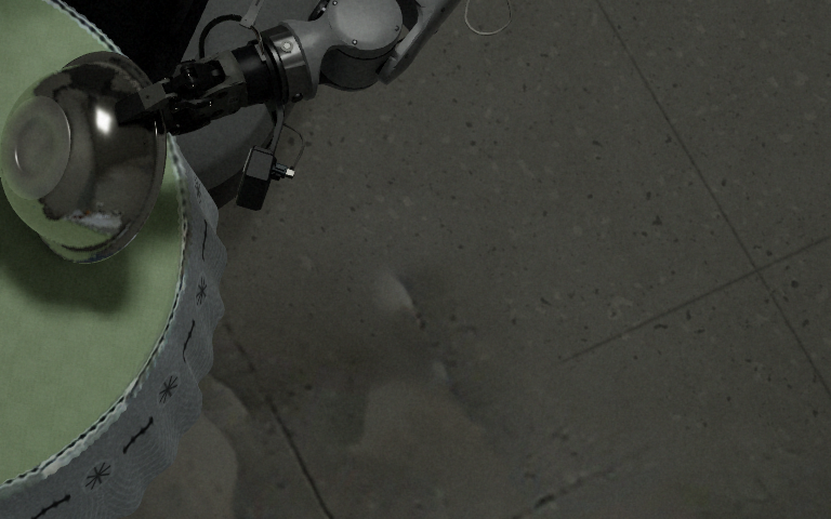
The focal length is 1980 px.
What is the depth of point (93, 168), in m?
1.867
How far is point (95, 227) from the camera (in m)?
1.899
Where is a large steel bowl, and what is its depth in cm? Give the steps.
Location: (120, 187)
Edges: (43, 75), (133, 238)
Span in pixels = √((133 − 43)² + (238 − 75)²) = 186 px
Real span ≈ 18.0 cm
Distance = focal length × real span / span in pixels = 1980 × 18.0 / 186 = 191.6 cm
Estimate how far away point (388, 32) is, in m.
1.923
